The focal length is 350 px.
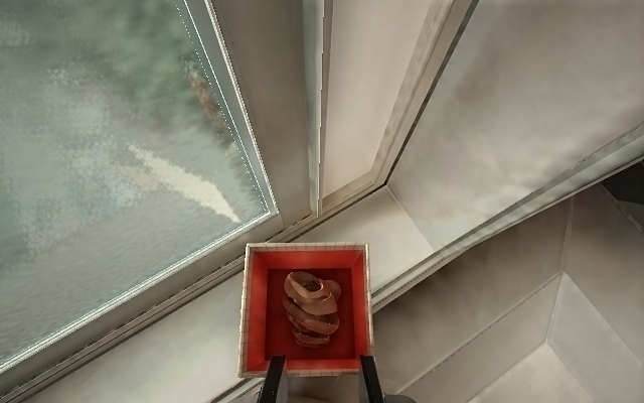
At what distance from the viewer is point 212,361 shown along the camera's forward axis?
26.1 centimetres

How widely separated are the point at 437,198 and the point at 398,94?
0.079 m

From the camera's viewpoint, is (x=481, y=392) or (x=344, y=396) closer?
(x=344, y=396)

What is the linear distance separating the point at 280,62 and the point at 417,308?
13.78 inches

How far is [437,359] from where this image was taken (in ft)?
1.253

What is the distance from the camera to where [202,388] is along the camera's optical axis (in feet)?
0.836

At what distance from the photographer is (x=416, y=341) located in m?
0.388

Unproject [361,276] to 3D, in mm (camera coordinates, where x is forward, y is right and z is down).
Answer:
(222, 25, 47)

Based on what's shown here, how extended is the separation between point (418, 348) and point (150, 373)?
0.267 meters

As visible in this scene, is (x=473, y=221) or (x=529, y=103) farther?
(x=473, y=221)

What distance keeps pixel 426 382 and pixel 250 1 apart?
1.346 feet

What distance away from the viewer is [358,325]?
0.239 meters

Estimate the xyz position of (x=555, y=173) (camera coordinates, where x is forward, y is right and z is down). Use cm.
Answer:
(14.4, 9.6, -1.1)

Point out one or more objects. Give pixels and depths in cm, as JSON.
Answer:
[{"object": "tan hair clip", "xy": [314, 293], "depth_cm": 22.7}]

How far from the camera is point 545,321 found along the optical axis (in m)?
0.468

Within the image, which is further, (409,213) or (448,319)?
(448,319)

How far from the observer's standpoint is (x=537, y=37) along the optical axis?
0.122m

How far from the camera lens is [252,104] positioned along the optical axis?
0.127 meters
